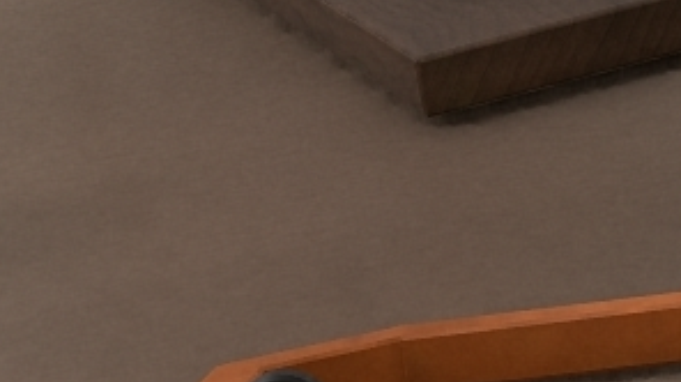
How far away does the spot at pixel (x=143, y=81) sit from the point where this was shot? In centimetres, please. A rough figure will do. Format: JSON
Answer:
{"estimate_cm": 114}
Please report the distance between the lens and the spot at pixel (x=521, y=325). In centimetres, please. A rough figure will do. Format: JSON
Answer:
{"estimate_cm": 88}
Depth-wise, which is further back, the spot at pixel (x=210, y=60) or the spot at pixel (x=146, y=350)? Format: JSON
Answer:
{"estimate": "spot at pixel (x=210, y=60)"}
